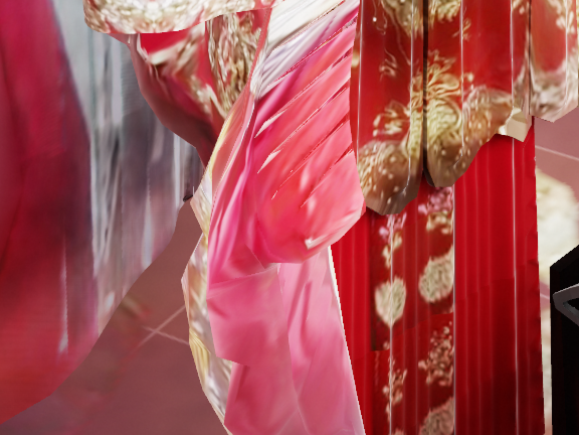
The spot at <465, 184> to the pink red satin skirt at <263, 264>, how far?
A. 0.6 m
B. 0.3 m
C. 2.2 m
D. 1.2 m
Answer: A
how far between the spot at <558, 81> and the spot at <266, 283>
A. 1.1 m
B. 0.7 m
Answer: B
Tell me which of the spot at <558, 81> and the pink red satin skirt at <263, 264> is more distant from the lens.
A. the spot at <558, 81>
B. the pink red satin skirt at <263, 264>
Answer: A
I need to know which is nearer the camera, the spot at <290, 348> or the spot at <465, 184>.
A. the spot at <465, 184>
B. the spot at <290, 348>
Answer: B
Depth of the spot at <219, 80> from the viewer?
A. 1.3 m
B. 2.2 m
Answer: B
